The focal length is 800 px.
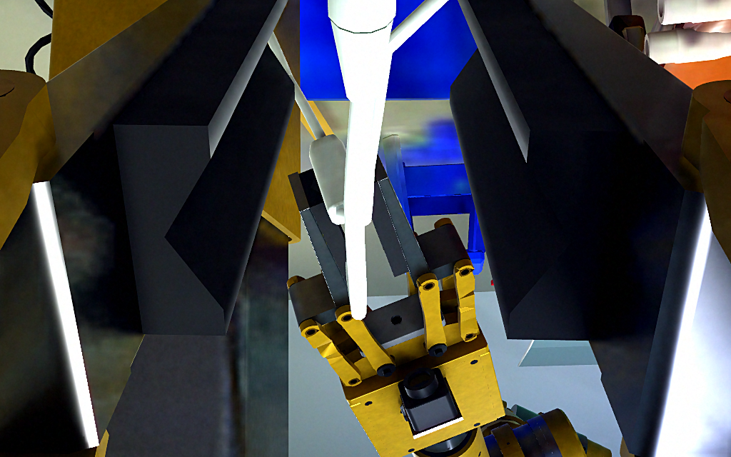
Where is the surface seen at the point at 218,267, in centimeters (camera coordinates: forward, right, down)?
(7.4, -1.4, 0.4)

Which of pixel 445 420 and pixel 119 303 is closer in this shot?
pixel 119 303

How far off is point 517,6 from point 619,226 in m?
0.049

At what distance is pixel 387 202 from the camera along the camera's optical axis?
33.3 centimetres

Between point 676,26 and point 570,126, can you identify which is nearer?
point 570,126

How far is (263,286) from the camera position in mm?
590

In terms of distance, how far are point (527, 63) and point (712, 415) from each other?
0.038m

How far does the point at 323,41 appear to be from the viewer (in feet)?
4.647

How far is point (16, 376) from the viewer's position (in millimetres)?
57

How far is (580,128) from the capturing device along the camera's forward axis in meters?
0.063

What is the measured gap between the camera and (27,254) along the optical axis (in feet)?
0.172

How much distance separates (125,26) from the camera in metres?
0.579

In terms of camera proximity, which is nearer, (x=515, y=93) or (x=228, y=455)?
(x=515, y=93)

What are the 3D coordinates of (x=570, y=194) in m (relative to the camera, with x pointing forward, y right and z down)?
(0.066, 0.017, -0.003)

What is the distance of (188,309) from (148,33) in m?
0.033

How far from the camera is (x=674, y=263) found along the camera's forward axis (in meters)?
0.053

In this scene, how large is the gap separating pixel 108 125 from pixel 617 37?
5.4 centimetres
